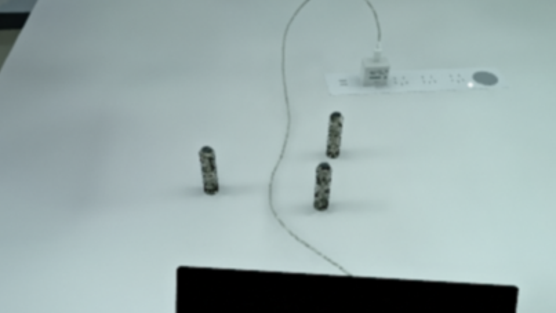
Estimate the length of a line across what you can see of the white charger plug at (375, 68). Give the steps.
True size ≈ 5.0 cm
Edge pixels: (375, 48), (375, 85)
Apparent size = 85 - 48 = 37 px
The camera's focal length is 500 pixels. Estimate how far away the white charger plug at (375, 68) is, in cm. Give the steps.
Depth = focal length · true size / apparent size = 500 · 5.0 / 37 = 67.6 cm
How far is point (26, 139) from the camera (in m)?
0.61
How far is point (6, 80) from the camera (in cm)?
69.8
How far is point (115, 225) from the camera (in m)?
0.52
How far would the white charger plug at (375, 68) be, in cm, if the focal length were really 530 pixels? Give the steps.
Depth = focal length · true size / apparent size = 530 · 5.0 / 37 = 71.6 cm
